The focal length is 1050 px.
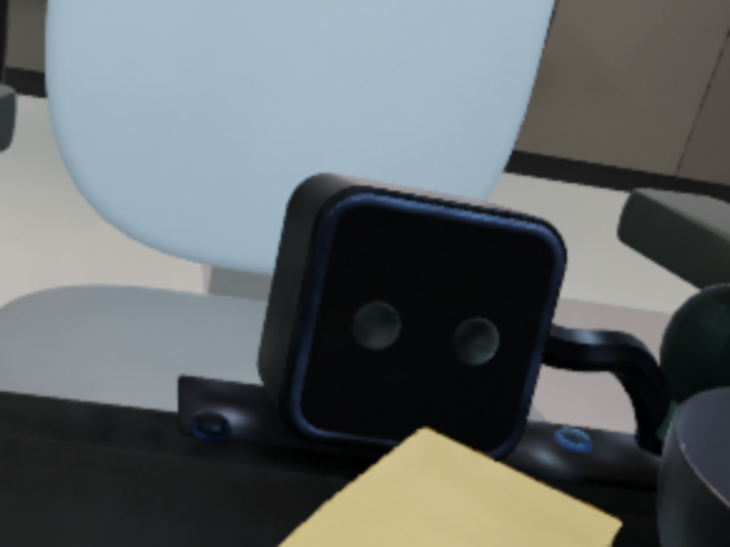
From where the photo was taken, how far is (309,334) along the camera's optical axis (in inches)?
6.98

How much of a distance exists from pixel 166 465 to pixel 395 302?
1.87 inches

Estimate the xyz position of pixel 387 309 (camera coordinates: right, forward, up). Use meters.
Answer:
(0.004, 0.180, -0.006)

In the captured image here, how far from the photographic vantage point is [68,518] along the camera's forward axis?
0.507 ft

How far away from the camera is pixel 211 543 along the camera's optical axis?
0.16 meters

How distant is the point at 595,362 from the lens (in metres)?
0.20

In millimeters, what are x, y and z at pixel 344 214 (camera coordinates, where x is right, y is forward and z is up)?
(-4, 176, 10)

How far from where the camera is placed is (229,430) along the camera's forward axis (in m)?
0.19

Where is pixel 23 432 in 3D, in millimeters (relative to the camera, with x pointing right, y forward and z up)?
(-59, 175, -27)

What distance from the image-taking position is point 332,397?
0.18 m

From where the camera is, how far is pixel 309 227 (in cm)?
17.9

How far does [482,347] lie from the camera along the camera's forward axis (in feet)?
0.61

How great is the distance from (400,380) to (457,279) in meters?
0.02

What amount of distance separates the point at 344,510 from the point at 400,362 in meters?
0.07

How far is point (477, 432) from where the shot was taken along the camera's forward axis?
0.618ft
